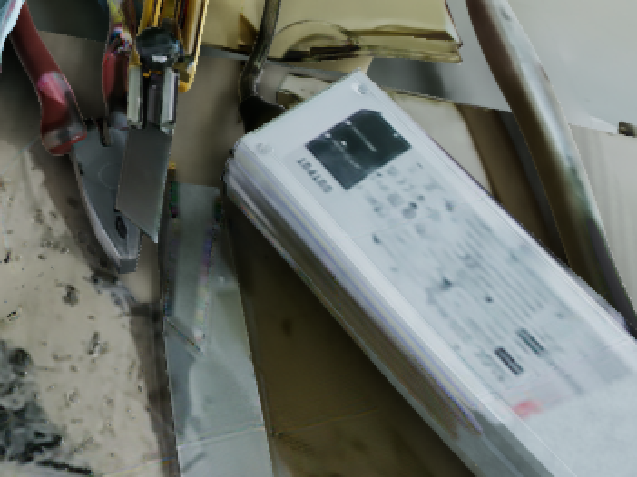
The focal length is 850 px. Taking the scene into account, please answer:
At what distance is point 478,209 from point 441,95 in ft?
0.380

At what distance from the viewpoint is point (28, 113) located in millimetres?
340

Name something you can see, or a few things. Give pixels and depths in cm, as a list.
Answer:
- yellow box cutter [149,89]: 32.3 cm
- white electronic box [474,338]: 29.0 cm

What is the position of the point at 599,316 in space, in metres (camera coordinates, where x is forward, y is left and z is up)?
(0.302, -0.095, -0.027)

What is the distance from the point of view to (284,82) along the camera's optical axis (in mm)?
376

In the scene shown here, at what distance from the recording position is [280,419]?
12.05 inches

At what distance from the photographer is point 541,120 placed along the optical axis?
383mm

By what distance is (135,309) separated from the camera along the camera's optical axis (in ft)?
1.020

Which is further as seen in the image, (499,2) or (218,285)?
(499,2)

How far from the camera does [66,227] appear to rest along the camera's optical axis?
31.9cm

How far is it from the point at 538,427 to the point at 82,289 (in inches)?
6.48

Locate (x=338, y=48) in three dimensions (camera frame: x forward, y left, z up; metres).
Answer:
(0.378, -0.008, 0.083)

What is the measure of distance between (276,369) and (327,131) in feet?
0.300

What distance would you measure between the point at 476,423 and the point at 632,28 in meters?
0.284

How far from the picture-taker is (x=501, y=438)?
276 millimetres

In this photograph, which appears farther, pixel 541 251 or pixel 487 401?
pixel 541 251

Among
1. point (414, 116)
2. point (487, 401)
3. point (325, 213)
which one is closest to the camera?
point (487, 401)

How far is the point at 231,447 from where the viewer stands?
29.3 cm
